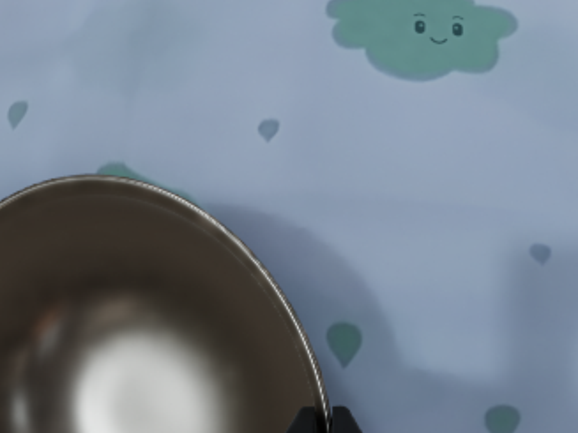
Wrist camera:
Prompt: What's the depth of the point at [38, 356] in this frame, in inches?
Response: 6.1 inches

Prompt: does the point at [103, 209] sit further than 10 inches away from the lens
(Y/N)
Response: N

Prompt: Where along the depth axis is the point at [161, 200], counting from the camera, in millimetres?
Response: 112 millimetres

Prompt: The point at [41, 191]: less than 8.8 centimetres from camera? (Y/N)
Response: N

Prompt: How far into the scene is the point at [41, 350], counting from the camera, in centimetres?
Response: 15.5 centimetres

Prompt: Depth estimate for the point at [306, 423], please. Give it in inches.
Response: 3.5 inches

